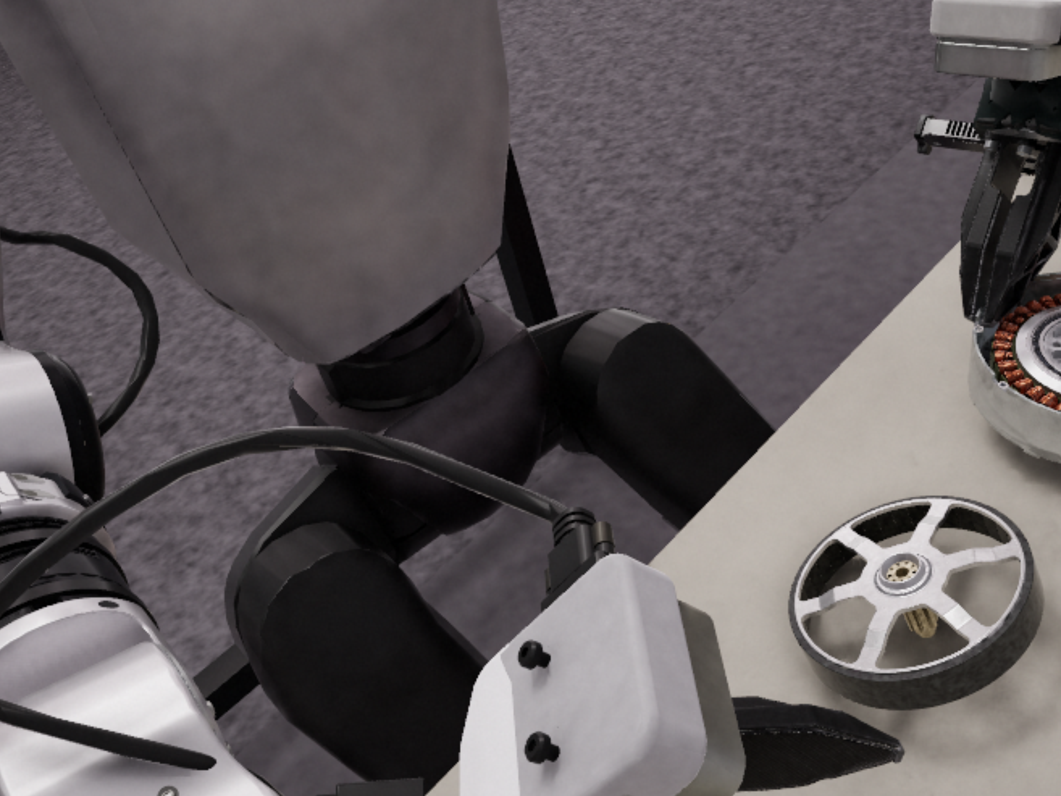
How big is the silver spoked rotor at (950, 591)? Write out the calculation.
Actual span ≈ 8.3 cm
Edge pixels: (798, 642), (1035, 563)
Span in pixels = √((1035 - 798)² + (642 - 563)²) = 250 px
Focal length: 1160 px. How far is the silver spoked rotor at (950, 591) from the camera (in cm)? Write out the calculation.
Depth = focal length × actual span / span in pixels = 1160 × 8.3 / 250 = 38.5 cm
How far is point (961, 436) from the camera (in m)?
0.48
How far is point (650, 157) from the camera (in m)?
2.36
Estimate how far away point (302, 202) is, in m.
0.50
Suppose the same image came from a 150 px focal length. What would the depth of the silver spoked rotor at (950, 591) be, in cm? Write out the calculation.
Depth = focal length × actual span / span in pixels = 150 × 8.3 / 250 = 5.0 cm
